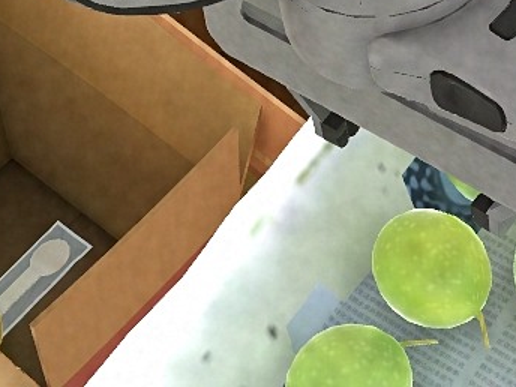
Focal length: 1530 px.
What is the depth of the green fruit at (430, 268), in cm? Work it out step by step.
Real size ≈ 5.7 cm
Endpoints: (373, 248), (490, 289)
Size in pixels = sqrt((490 - 373)^2 + (289 - 248)^2) = 124 px
Depth = focal length * real size / size in pixels = 1530 * 5.7 / 124 = 70.3 cm
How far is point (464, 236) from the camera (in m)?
0.714
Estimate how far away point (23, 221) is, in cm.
118.4
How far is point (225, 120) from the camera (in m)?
0.946
